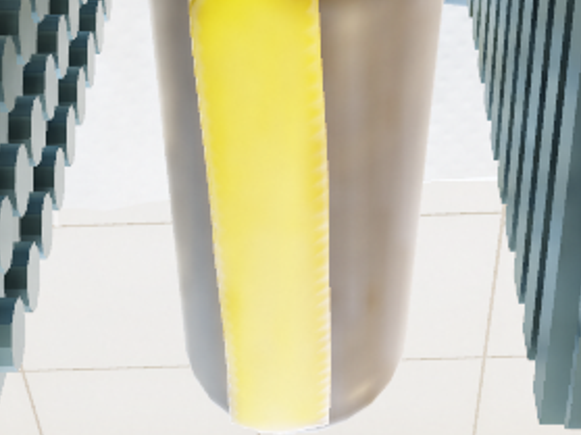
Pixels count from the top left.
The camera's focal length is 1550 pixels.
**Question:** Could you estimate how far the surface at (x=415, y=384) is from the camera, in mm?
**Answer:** About 1736 millimetres

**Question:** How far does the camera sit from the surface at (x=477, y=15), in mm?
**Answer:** About 93 millimetres

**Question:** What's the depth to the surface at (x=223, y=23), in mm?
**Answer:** About 104 millimetres

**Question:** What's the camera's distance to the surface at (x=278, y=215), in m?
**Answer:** About 0.122 metres

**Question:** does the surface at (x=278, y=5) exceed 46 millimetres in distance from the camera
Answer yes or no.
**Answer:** Yes

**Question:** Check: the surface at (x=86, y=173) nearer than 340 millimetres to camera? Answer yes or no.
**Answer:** Yes

